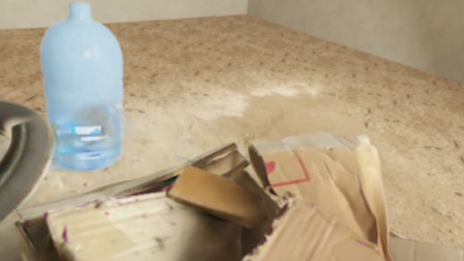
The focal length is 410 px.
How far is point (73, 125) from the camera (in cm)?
117.3
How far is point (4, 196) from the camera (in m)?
0.87
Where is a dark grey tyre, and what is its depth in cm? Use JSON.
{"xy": [33, 134], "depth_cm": 101.5}
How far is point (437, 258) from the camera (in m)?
0.39
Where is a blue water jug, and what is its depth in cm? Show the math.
Location: (86, 42)
Edge pixels: (81, 2), (81, 169)
Span in the image = 169 - 2 = 167 px
Physical span: about 47.2 cm
Distance from the camera = focal length * physical span / span in the image = 410 * 47.2 / 167 = 115.9 cm
